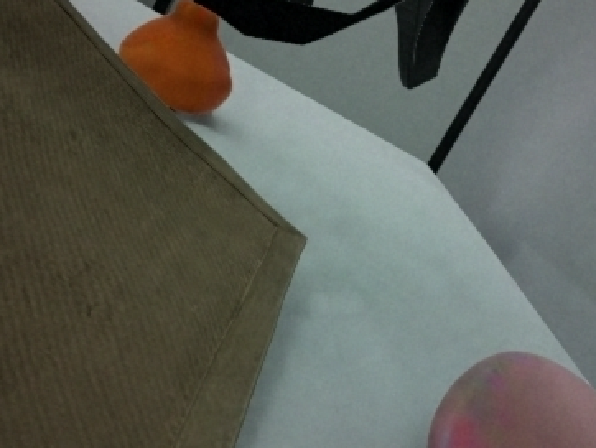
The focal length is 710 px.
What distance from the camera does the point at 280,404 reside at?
0.738 ft

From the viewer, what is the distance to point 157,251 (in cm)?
22.7

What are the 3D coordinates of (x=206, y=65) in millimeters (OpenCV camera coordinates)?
(-65, -115, 519)

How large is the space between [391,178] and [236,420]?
0.609m

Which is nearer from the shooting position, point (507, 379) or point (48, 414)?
point (48, 414)

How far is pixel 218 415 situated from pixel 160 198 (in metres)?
0.095

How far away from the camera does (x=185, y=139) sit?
29.6cm

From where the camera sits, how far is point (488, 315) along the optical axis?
1.493ft

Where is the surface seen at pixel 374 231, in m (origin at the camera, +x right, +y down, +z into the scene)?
(0.055, 0.005, 0.506)

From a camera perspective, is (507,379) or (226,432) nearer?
(226,432)

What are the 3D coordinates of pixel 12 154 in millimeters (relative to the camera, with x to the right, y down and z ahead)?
(-80, -20, 207)

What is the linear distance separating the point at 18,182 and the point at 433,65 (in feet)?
0.717

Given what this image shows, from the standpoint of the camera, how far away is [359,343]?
0.302 metres

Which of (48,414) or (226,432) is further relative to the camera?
(226,432)

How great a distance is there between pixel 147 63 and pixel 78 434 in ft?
1.306

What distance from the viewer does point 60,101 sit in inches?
9.71

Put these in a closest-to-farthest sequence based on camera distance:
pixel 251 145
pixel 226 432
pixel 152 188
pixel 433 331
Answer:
pixel 226 432 < pixel 152 188 < pixel 433 331 < pixel 251 145

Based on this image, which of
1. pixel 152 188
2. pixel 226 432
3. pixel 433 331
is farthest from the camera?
pixel 433 331

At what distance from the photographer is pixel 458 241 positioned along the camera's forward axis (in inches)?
25.29

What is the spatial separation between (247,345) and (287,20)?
0.116 meters

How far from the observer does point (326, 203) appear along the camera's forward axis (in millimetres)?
508

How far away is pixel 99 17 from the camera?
0.739 metres

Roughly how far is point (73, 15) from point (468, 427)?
0.216 m
